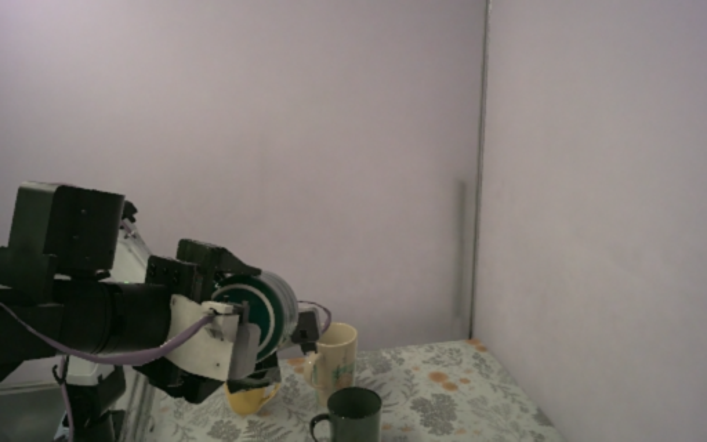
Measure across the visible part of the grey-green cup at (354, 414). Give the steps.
Actual span ≈ 10.3 cm
Opposite edges: (317, 414), (380, 414)
Apparent span = 380 - 317 = 63 px
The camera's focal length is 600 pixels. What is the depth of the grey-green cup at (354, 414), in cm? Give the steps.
Depth = focal length * actual span / apparent span = 600 * 10.3 / 63 = 98.1 cm
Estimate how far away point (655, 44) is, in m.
0.751
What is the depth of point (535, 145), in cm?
106.2
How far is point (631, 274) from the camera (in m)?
0.828
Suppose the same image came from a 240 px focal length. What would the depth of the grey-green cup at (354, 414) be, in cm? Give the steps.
Depth = focal length * actual span / apparent span = 240 * 10.3 / 63 = 39.2 cm
